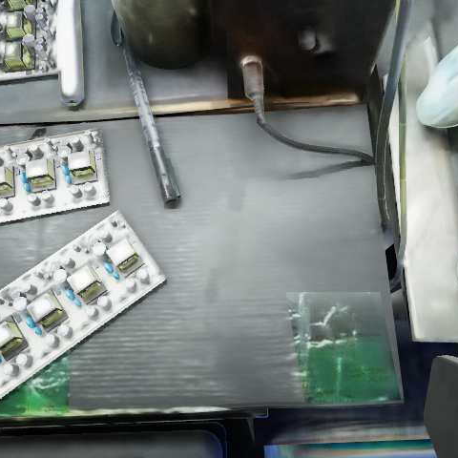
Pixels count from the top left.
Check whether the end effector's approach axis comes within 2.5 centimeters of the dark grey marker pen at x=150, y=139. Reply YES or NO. NO
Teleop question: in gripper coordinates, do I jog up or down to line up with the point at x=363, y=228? down
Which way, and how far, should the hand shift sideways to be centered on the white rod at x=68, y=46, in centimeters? left 11.8 centimeters
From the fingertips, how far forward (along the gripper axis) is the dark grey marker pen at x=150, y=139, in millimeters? 301 millimeters
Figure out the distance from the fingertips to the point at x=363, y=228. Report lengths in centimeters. 29.3 centimeters
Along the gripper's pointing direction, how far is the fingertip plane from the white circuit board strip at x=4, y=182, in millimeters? 277 millimeters
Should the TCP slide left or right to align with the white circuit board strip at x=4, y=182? left
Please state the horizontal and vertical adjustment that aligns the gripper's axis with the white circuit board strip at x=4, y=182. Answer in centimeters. left 15.5 centimeters, then down 1.8 centimeters
